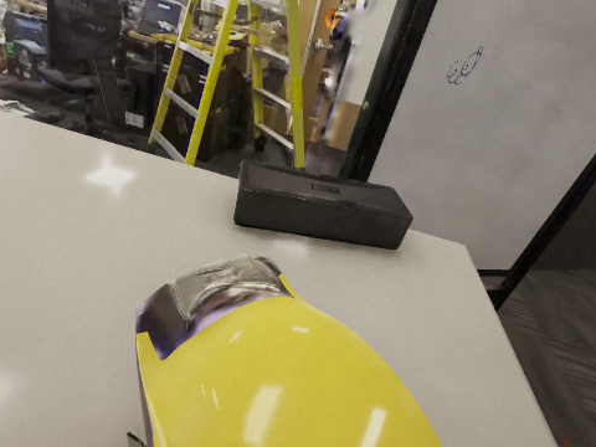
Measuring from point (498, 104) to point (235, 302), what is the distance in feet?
2.527

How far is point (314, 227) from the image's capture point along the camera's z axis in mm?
244

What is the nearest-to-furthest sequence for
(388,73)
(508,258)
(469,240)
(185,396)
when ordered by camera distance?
1. (185,396)
2. (388,73)
3. (469,240)
4. (508,258)

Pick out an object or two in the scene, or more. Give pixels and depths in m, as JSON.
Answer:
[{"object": "black box", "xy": [293, 193], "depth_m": 0.236}]

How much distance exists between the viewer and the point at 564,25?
0.634 meters

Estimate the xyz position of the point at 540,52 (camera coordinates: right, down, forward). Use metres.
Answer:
(0.433, -0.305, 0.653)

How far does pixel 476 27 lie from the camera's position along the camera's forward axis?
594mm

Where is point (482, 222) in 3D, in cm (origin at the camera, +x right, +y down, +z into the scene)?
(44.6, -0.1, 88.1)

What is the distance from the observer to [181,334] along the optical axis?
0.072m

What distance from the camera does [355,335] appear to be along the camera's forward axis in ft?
0.259

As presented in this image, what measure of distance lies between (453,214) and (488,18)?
0.401 meters

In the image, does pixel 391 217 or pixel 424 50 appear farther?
pixel 424 50

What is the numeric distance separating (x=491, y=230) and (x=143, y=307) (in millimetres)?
976

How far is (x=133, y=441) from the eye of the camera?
0.079 meters

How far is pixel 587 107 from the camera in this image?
0.756 meters

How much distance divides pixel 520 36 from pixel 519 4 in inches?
2.11

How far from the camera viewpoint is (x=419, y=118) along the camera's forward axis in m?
0.665

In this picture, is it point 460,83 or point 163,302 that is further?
point 460,83
